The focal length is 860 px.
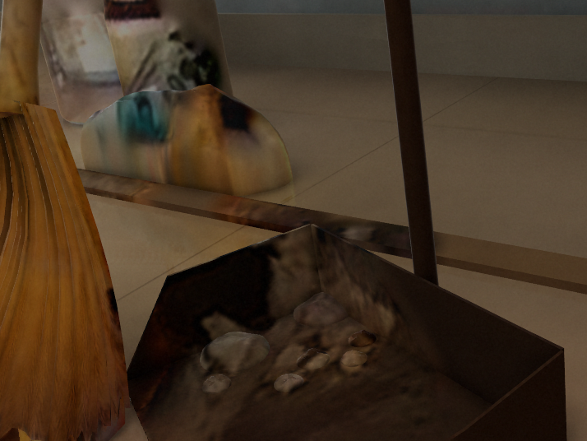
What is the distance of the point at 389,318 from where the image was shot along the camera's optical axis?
0.70 meters

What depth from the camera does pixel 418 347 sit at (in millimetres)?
673

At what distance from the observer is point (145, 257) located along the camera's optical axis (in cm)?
95.5

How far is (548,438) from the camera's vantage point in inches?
21.33

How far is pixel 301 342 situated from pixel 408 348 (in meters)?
0.10

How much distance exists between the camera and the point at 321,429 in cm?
61.7

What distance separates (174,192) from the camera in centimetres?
110.7

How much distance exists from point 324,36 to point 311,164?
21.13 inches

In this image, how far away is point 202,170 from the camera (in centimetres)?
108.8

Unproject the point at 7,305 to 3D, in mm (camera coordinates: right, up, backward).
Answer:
(-229, -69, -712)

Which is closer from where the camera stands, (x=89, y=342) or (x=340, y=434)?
(x=340, y=434)

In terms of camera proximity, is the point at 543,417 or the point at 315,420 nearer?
the point at 543,417

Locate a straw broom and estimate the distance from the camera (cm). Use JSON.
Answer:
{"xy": [49, 317], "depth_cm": 67.8}

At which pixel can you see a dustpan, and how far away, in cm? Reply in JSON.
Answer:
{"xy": [335, 406], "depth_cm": 64.0}

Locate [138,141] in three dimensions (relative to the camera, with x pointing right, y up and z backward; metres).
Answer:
(-0.203, 0.103, -1.158)

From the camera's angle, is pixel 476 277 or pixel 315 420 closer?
pixel 315 420

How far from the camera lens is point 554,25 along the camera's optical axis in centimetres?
131.2

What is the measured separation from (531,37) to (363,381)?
85.9 cm

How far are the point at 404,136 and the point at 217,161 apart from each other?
507mm
